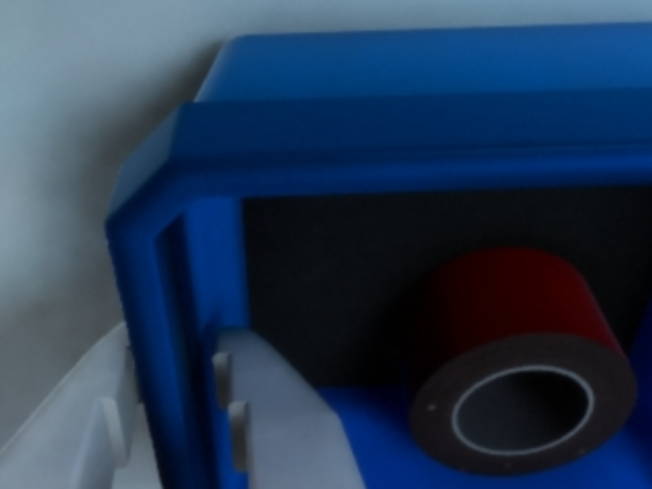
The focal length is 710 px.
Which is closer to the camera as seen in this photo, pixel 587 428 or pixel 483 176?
pixel 483 176

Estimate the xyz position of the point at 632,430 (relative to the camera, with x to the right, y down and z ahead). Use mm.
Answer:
(70, 43, 173)

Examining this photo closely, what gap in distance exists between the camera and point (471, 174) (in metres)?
0.076

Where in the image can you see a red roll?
(498, 404)

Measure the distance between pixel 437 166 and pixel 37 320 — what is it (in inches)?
5.07

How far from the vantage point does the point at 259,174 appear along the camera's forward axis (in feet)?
0.243

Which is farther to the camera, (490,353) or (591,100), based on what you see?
(490,353)

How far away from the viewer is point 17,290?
165mm

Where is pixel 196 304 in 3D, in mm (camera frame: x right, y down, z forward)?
(-19, 9, 102)

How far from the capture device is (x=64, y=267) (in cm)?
16.1

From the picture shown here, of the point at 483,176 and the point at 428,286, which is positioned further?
the point at 428,286

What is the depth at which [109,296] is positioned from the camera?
6.58 inches

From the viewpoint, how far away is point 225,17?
127 millimetres

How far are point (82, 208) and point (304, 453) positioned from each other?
0.295ft

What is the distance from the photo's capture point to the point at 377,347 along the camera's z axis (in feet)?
0.556

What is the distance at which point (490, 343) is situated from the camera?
0.134 metres

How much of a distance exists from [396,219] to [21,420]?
121 mm

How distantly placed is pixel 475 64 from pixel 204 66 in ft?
0.174
